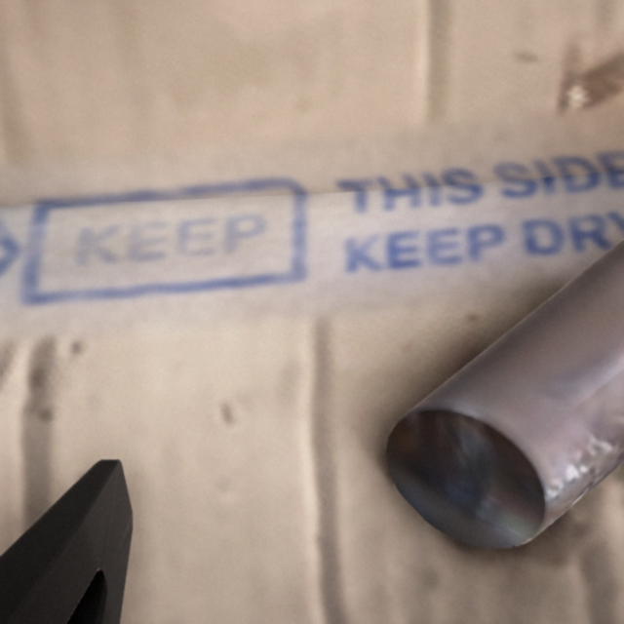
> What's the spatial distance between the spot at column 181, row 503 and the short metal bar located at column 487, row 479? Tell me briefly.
55 millimetres
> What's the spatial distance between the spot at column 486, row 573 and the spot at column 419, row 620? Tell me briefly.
14 millimetres
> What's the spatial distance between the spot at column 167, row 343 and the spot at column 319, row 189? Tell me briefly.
44 millimetres
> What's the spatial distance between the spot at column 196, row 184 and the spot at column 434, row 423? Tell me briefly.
70 millimetres
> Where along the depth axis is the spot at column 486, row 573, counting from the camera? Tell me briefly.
126 millimetres from the camera.
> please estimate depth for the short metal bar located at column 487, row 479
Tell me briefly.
The depth is 114 millimetres.
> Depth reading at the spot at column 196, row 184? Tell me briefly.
Depth: 147 millimetres.
